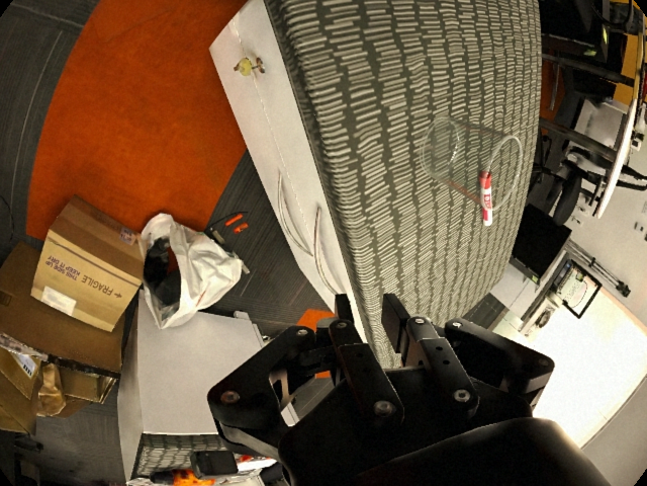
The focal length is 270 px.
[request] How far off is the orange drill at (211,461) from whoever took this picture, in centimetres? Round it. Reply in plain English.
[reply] I'd estimate 47 cm.
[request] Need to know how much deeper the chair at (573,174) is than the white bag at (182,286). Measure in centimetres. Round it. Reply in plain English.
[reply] Approximately 51 cm.
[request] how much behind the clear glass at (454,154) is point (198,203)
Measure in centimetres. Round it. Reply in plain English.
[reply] Point (198,203) is 53 cm farther back.
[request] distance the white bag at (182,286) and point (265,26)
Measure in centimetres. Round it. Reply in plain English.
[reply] roughly 57 cm
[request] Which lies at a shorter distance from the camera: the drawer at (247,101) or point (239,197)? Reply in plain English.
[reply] The nearer one is the drawer at (247,101).
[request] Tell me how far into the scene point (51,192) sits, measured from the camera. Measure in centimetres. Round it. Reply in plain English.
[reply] Around 49 cm.
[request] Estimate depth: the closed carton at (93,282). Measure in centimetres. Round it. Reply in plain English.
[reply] Roughly 51 cm.
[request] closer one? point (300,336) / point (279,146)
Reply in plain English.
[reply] Pretty sure it's point (300,336).
